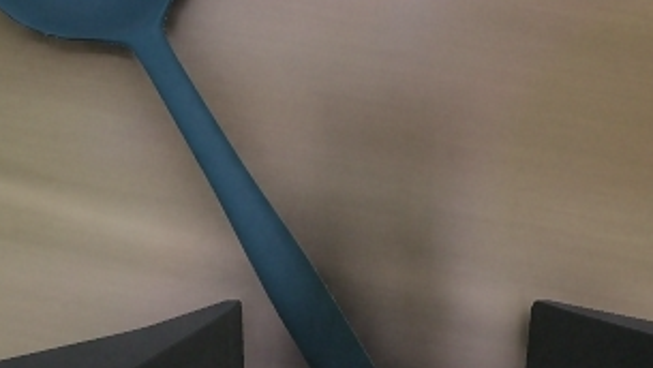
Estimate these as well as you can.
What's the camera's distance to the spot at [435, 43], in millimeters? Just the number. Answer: 134
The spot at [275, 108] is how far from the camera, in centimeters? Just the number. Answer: 13.0
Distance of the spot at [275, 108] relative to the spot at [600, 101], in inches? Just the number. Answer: 2.3
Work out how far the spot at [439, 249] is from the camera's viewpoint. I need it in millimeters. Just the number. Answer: 123
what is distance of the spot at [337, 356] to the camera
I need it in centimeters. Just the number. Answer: 10.9
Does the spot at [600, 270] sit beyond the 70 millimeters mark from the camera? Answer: Yes.
